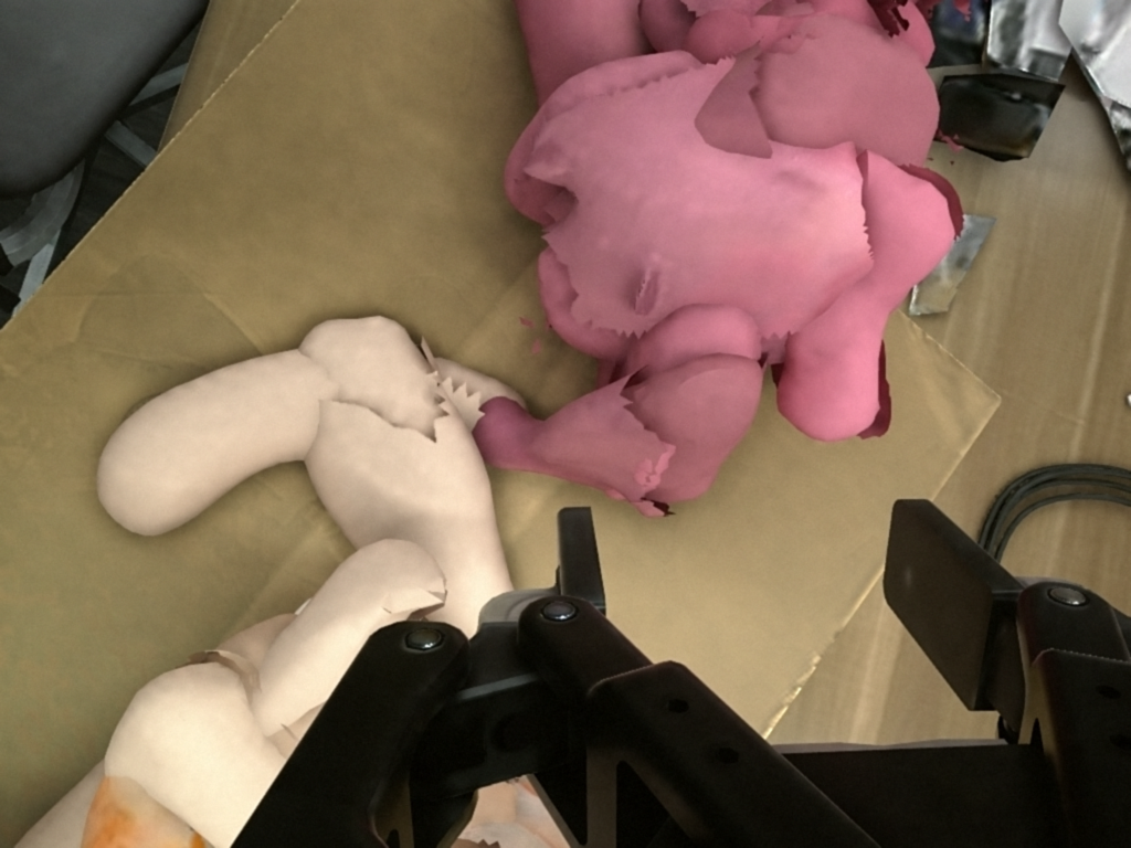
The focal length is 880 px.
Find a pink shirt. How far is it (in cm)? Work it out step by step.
Pixel: (663, 125)
Opposite edges: (538, 258), (942, 258)
Apparent size = 942 − 538 = 404 px
True size ≈ 13.1 cm
Depth = focal length × true size / apparent size = 880 × 13.1 / 404 = 28.5 cm
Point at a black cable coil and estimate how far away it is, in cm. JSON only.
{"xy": [1064, 469], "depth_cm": 67.8}
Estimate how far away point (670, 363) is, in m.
0.29
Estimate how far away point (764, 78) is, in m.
0.27
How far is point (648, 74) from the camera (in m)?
0.28
